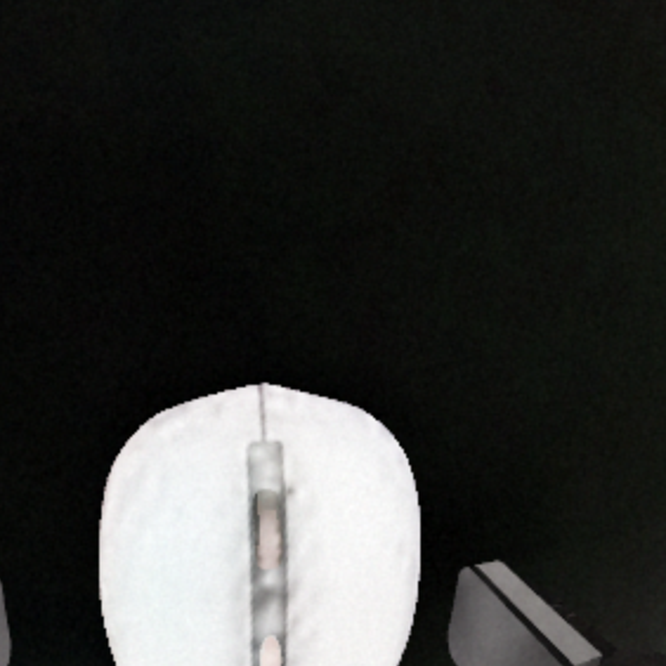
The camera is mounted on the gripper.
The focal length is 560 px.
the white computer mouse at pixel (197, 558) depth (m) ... 0.083
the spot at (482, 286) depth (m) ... 0.122
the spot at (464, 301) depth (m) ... 0.122
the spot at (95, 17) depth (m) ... 0.098
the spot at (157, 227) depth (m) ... 0.107
